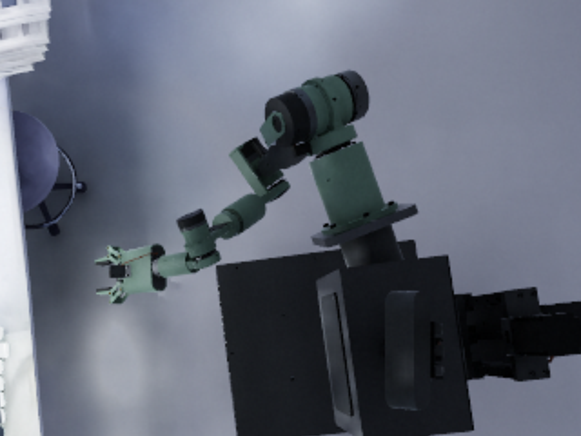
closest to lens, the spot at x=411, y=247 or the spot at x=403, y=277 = spot at x=403, y=277
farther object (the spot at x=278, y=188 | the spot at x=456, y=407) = spot at x=278, y=188
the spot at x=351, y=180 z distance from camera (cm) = 115.3
